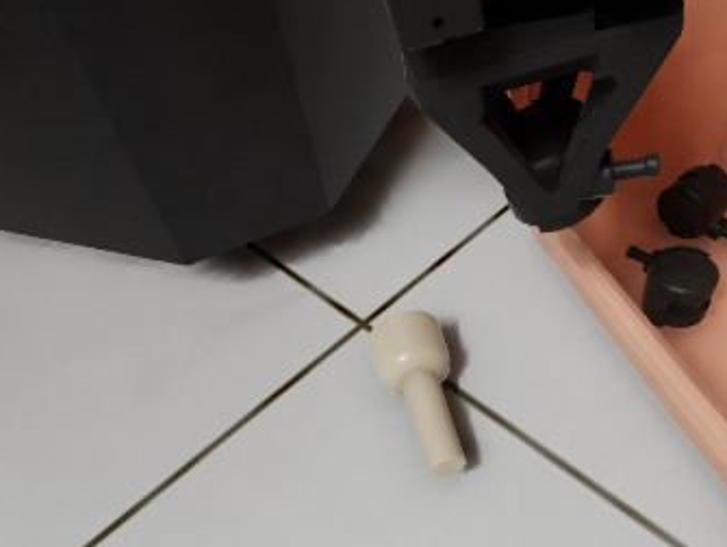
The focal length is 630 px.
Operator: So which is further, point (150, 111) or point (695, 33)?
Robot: point (695, 33)
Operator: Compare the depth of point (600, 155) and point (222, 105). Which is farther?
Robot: point (222, 105)
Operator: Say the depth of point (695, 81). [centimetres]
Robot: 39.6
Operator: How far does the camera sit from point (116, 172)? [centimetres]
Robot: 33.6
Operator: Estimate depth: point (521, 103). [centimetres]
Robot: 35.2
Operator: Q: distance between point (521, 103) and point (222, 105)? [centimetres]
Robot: 15.8
